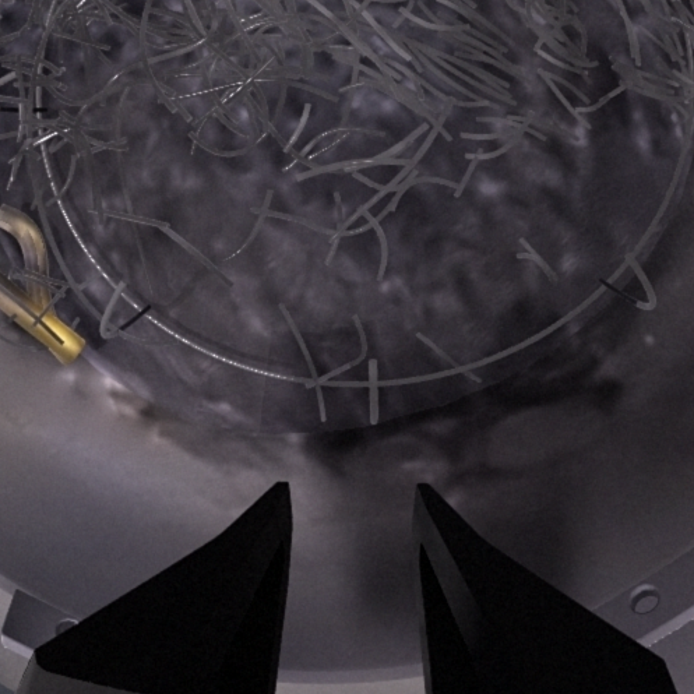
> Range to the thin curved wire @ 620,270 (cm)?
15.9 centimetres.
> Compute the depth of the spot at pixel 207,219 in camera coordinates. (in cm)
16.6 centimetres.
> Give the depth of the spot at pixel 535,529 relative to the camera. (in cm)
16.7 centimetres.
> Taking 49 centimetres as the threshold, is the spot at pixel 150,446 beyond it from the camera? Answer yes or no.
No.
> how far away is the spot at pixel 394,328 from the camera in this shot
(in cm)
19.1 centimetres.
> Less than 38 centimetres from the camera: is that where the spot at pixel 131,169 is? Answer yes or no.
Yes.
